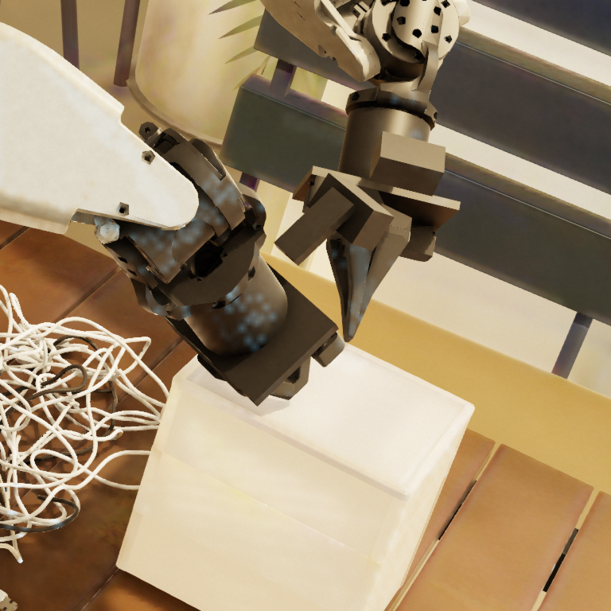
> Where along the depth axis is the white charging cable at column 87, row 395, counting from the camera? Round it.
1.4 m.
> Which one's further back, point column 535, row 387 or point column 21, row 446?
Point column 535, row 387.
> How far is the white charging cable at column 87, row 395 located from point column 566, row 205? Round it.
1.1 m.
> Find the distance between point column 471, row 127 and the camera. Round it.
2.3 m.
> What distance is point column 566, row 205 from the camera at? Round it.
2.4 m.
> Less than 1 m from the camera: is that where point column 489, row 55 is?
No.
